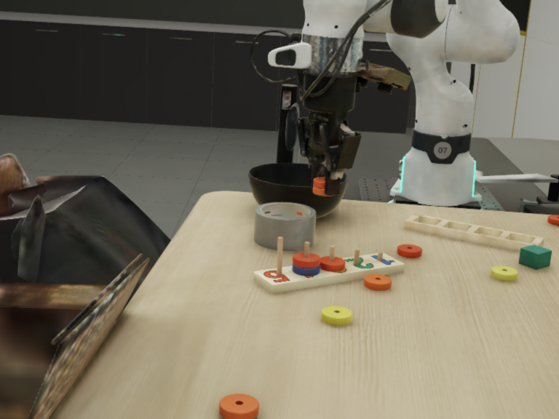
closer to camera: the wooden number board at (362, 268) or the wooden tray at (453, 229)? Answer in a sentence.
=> The wooden number board is closest.
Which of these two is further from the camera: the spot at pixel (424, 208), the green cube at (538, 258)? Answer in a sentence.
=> The spot at pixel (424, 208), it's more distant.
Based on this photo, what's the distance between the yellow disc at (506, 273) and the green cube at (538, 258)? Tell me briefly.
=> Around 7.9 cm.
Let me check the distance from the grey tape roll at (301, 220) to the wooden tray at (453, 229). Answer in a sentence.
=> That's roughly 27.1 cm.
